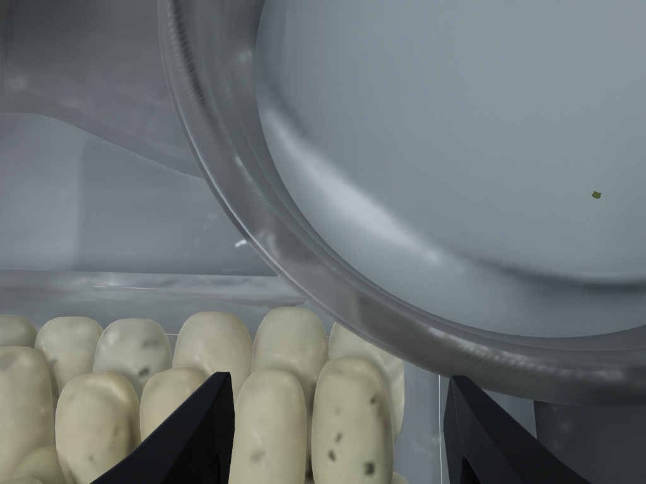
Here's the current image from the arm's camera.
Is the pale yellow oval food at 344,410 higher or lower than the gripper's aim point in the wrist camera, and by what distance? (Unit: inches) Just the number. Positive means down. 2.9
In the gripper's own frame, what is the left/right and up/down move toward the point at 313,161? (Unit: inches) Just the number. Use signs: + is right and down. (-0.3, -0.3)
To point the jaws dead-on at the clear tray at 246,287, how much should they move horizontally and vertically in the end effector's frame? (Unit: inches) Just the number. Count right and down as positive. (-1.5, 2.1)
